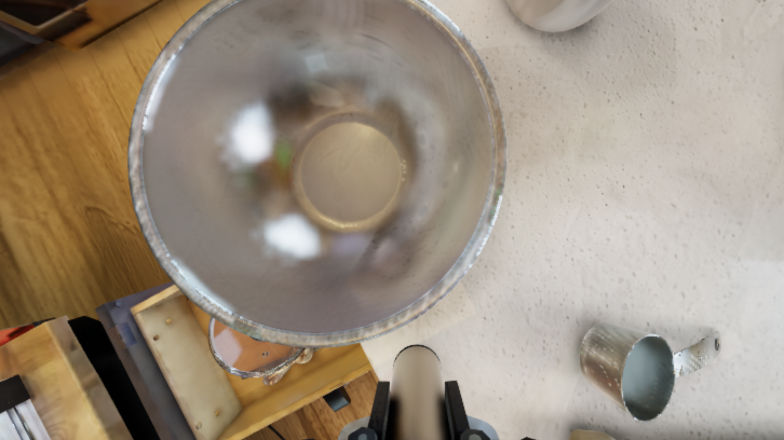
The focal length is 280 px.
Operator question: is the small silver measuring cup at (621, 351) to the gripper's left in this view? No.
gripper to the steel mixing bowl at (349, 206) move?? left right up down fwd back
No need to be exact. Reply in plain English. Should be 2 in to the left, 4 in up and 2 in forward.
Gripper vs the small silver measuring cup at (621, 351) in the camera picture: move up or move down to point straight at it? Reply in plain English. Up, in the camera frame.
